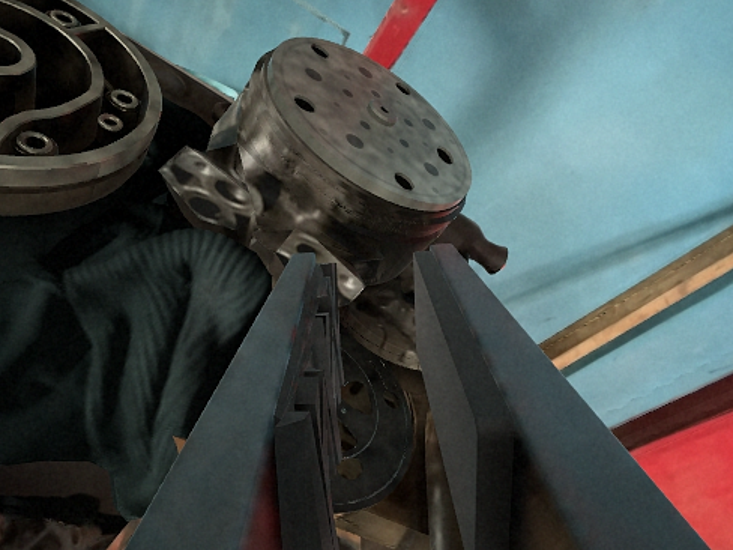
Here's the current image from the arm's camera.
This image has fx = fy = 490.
Query: Going by depth from the camera, is the round metal machine component at (353,110) the nearer one relative to pixel (209,259)?
Result: no
Query: i need the depth for the wooden batten at (571,344)
Result: 89.2 cm from the camera.
Query: Say the depth of pixel (368,326).
Result: It's about 26.2 cm away.
Query: For this image, determine the depth of pixel (17,211).
Result: Roughly 17.0 cm.
Query: Camera distance of pixel (269,426)?
Result: I'd say 4.0 cm.
